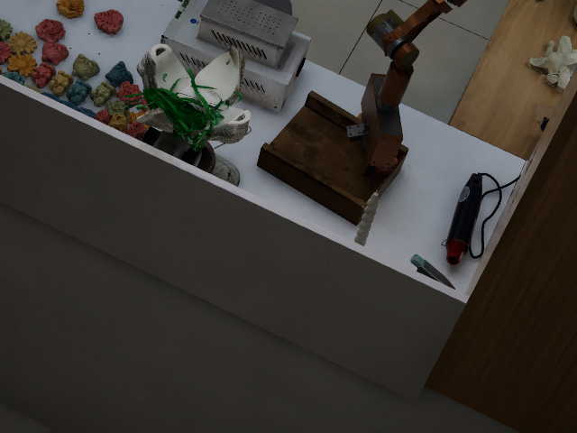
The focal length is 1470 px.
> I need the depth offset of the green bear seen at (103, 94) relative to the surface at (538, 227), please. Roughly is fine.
Approximately 0.6 m.
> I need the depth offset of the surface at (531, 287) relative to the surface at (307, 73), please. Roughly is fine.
Approximately -0.7 m.
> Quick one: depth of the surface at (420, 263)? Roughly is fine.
Approximately 2.4 m.
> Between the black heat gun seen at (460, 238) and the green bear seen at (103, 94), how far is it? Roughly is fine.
Approximately 0.7 m.
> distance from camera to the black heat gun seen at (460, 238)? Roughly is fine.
Approximately 2.7 m.
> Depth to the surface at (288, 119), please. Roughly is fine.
Approximately 2.9 m.
